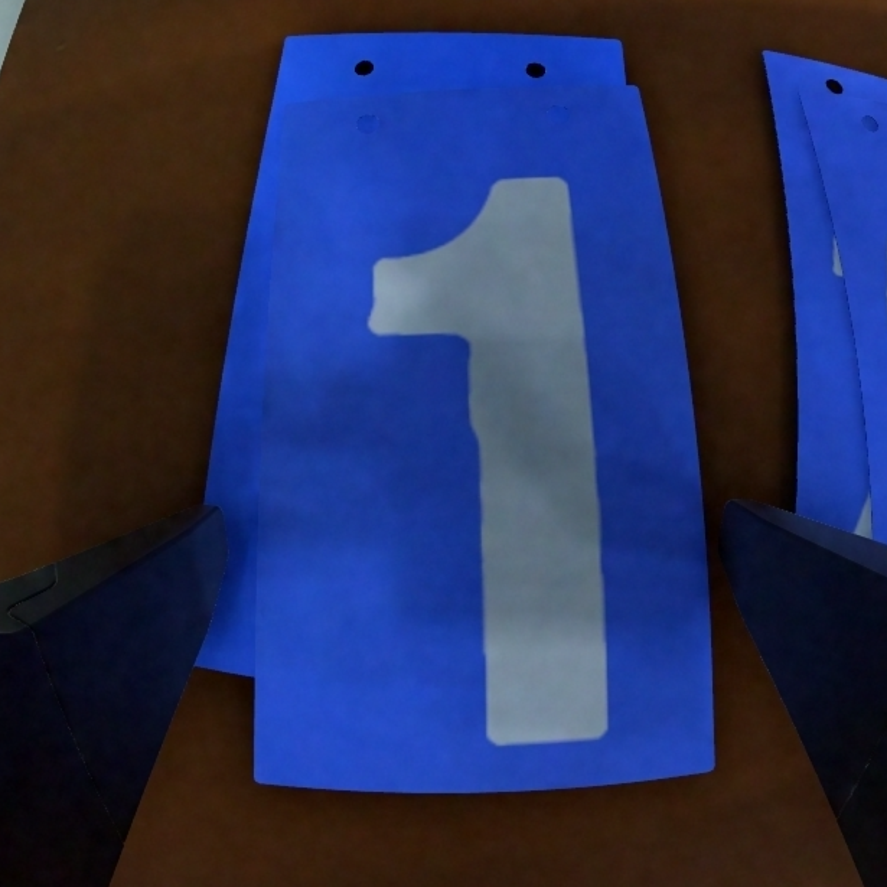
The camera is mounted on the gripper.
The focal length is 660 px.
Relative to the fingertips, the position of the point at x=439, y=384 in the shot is higher.
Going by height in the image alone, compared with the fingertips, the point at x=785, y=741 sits lower.
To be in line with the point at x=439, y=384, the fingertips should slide 0.007m left.
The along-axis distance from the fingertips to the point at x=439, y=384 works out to 0.018m.
